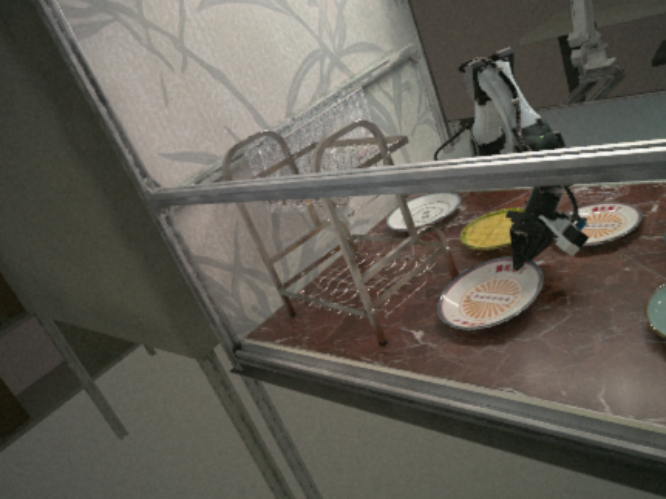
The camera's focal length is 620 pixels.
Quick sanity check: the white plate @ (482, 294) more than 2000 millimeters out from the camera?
no
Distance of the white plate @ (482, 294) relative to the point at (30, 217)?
about 1321 millimeters
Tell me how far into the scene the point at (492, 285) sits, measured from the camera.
about 1187 millimeters
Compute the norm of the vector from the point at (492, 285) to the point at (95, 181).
about 881 millimeters
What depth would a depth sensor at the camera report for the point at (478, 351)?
about 1052 millimeters
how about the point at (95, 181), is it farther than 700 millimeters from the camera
yes
